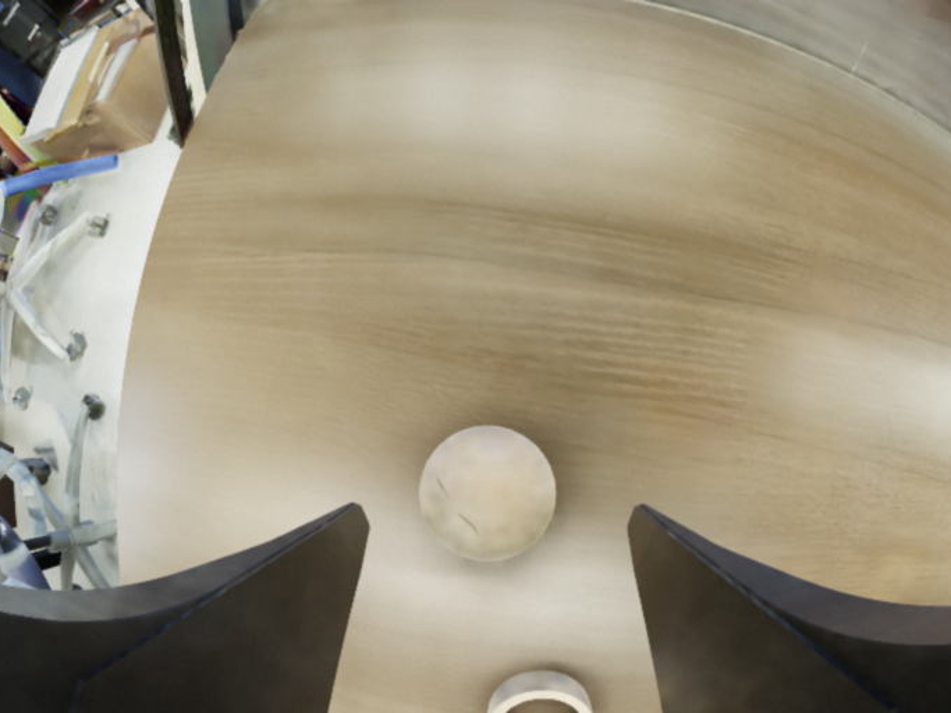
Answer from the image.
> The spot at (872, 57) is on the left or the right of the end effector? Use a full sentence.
The lateral correction needed for the spot at (872, 57) is to the right.
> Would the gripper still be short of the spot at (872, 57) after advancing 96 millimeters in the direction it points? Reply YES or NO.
YES.
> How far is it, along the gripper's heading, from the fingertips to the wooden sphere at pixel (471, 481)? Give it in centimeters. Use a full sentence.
Along the gripper's pointing direction, the wooden sphere at pixel (471, 481) lies ahead of the fingertips by 0.7 centimeters.
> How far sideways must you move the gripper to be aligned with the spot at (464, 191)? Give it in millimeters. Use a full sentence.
The lateral shift required before the jaws line up with the spot at (464, 191) is 14 millimeters left.
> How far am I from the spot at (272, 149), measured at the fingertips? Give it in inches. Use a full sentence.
The spot at (272, 149) sits 7.2 inches from the gripper's fingertips.
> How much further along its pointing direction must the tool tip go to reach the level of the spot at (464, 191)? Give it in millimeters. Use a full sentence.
The gripper's remaining advance to be level with the spot at (464, 191) is 109 millimeters.
